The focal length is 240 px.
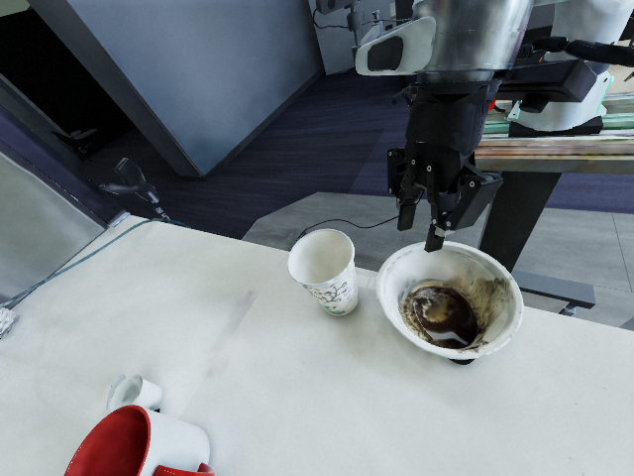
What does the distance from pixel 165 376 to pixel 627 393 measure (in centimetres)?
56.1

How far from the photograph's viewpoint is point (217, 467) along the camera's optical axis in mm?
287

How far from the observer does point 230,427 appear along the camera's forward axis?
311 mm

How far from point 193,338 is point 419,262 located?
392 mm

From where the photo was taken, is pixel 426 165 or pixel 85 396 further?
pixel 85 396

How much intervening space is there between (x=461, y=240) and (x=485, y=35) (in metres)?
1.393

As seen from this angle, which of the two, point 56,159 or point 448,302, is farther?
point 56,159

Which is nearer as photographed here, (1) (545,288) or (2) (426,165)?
(2) (426,165)

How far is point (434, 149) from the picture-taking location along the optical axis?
0.815 ft

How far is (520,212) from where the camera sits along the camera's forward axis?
0.777 metres

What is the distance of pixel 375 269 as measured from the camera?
1415 mm

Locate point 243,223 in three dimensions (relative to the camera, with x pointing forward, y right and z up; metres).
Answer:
(2.121, -0.644, 0.125)

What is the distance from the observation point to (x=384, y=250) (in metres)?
1.484

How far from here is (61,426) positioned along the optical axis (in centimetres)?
38.3

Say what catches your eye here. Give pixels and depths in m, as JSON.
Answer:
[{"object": "grabber", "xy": [133, 172], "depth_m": 0.752}, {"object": "paper cup", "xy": [329, 248], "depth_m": 0.355}, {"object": "white bowl", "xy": [469, 305], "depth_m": 0.318}]

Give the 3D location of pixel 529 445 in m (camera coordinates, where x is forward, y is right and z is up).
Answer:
(0.226, 0.198, -0.193)

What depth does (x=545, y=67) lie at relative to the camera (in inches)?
8.07

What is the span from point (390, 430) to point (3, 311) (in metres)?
0.909
